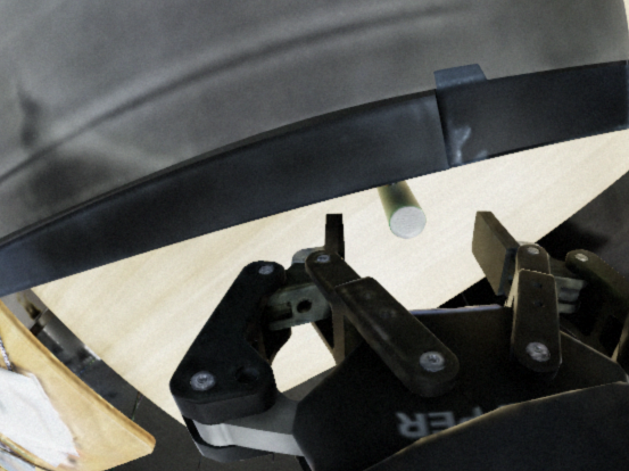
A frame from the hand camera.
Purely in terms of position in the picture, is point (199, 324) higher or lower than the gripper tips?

lower

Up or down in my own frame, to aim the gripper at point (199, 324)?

down

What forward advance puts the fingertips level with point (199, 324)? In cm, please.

21.0 cm

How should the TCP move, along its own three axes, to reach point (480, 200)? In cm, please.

12.7 cm right; 6.8 cm down; 21.5 cm forward

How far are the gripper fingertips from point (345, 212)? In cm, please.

23.0 cm

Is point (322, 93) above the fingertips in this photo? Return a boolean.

true

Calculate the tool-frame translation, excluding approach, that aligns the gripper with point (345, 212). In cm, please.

2.4 cm left; 8.2 cm down

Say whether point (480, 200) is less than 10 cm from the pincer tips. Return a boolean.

false

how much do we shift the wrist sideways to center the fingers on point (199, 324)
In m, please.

0.215 m left

